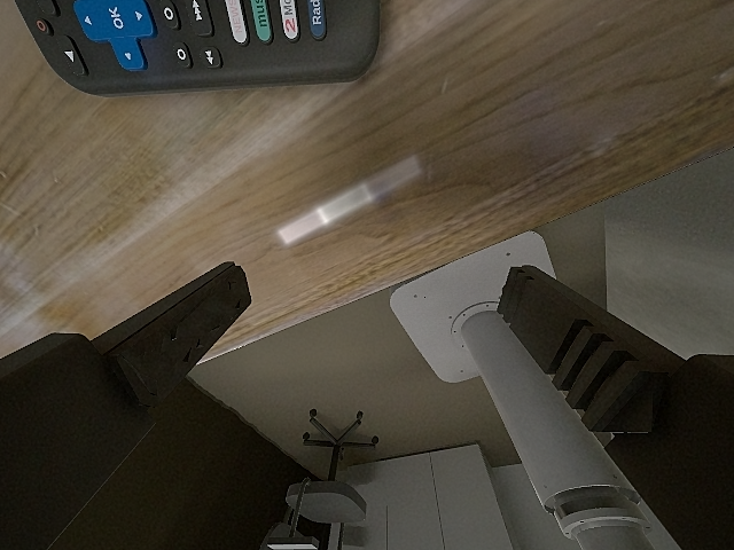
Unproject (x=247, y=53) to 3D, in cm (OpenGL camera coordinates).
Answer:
(-4.7, 8.7, -8.6)

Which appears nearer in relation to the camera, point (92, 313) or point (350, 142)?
point (350, 142)

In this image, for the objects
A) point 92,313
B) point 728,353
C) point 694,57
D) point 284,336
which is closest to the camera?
point 694,57

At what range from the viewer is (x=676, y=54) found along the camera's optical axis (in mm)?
92

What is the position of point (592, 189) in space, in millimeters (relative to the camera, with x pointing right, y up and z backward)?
(121, 46, -117)

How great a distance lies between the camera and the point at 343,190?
0.126m

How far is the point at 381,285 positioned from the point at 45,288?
270 millimetres

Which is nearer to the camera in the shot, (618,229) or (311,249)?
(311,249)

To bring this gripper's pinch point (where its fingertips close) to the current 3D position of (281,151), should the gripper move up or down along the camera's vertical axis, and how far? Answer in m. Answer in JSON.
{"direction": "up", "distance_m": 0.071}

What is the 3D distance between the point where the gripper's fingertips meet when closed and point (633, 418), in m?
0.057

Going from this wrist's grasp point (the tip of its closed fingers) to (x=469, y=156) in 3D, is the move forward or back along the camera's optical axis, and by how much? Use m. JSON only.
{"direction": "forward", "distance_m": 0.043}

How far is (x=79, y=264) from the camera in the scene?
0.533ft

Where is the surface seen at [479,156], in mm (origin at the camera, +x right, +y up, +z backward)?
(59, 62, -113)

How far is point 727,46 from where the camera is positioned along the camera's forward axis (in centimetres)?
9.0

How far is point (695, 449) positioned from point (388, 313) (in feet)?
4.031

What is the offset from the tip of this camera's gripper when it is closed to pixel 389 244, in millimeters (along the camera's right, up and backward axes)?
(12, 23, -69)

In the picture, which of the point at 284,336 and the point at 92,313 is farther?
the point at 284,336

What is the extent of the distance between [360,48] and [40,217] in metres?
0.231

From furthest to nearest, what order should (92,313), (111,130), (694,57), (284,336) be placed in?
(284,336)
(92,313)
(111,130)
(694,57)

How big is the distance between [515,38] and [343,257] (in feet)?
0.426

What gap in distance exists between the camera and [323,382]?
1.561m

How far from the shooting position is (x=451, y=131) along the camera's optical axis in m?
0.109

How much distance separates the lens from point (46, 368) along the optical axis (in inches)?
1.20

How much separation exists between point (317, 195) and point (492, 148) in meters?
0.097

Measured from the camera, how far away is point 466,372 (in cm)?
98.0

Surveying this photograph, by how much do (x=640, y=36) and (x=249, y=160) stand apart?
0.606 feet

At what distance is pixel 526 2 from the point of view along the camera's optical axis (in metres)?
0.088
